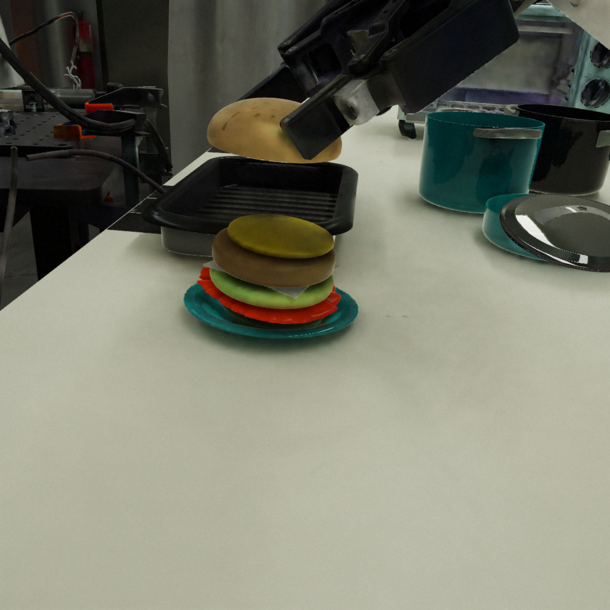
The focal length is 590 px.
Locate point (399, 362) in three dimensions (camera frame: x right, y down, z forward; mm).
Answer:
(49, 30, 307)

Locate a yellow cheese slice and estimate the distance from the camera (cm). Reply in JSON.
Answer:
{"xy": [285, 234], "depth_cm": 32.1}

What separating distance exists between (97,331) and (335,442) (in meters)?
0.152

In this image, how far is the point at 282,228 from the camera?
1.075 feet

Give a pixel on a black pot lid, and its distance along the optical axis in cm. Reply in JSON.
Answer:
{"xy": [581, 239], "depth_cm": 42.8}

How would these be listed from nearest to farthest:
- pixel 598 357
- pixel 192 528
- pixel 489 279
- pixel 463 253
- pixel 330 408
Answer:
pixel 192 528 < pixel 330 408 < pixel 598 357 < pixel 489 279 < pixel 463 253

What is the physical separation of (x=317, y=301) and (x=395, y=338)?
0.170ft

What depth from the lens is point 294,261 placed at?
12.11 inches

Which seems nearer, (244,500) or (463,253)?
(244,500)

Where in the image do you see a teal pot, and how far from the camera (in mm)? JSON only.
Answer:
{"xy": [460, 179], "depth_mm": 557}

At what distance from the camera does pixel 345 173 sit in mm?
559

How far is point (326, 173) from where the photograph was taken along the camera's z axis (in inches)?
23.79

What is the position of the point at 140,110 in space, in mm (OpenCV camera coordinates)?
(-274, -323, 988)

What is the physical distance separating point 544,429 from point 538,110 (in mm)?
562

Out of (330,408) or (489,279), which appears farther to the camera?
(489,279)

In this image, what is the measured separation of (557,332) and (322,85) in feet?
0.644

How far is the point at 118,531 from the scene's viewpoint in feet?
0.646

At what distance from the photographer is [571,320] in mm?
365

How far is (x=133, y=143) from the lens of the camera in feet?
2.011

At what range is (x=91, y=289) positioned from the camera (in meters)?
0.370
